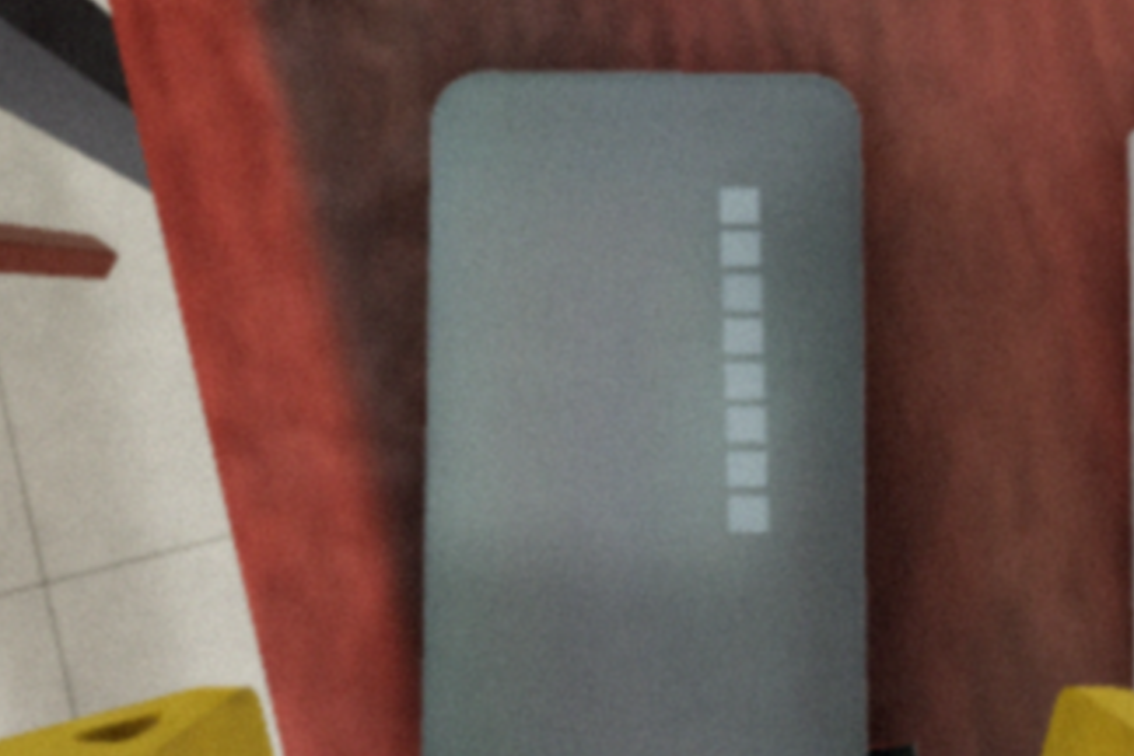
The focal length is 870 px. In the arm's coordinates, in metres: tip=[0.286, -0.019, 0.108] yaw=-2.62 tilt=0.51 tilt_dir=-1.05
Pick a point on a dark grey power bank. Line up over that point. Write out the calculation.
Dark grey power bank: at (659, 330)
Going straight down, the gripper lands at: (654, 649)
Error right in the image ≈ 0.001 m
Error up in the image ≈ 0.050 m
Image right, in the arm's axes = (cos(yaw), sin(yaw)) = (cos(-2.62), sin(-2.62)) = (-0.867, -0.498)
Image up, in the arm's axes = (-sin(yaw), cos(yaw)) = (0.498, -0.867)
Move = error right × image right + error up × image up = 0.001 × (-0.867, -0.498) + 0.050 × (0.498, -0.867) = (0.024, -0.044) m
Target = tip + move = (0.286, -0.019) + (0.024, -0.044) = (0.310, -0.063) m
Length of the move = √(0.024² + (-0.044)²) = 0.050 m
Lined up before moving (within 0.02 m)? 0.050 ≥ 0.02, so no
